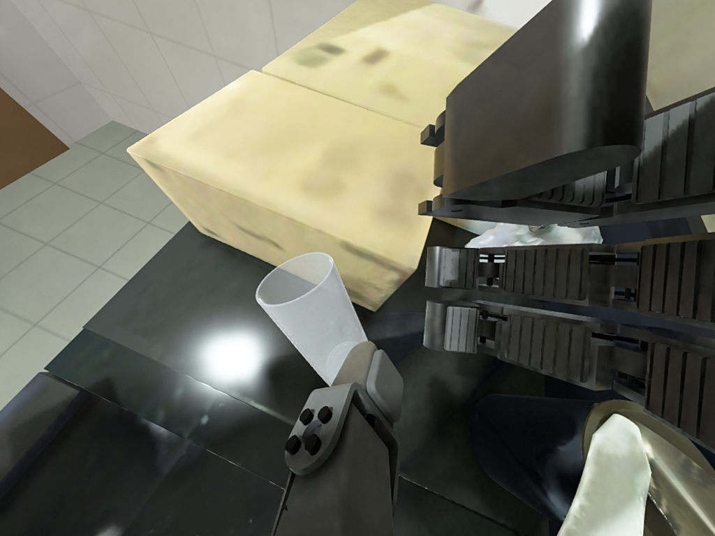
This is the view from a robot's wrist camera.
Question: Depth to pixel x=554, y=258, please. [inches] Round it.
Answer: Depth: 4 inches.

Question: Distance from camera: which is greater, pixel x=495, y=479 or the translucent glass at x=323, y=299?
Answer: Pixel x=495, y=479, it's more distant.

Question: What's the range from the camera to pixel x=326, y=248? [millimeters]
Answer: 216 millimeters, roughly.

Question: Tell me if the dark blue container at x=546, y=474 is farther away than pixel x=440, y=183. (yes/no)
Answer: yes

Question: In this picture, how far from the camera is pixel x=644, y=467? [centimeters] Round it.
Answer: The camera is 13 centimeters from pixel x=644, y=467.

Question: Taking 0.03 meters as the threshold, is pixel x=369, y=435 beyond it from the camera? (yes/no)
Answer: yes

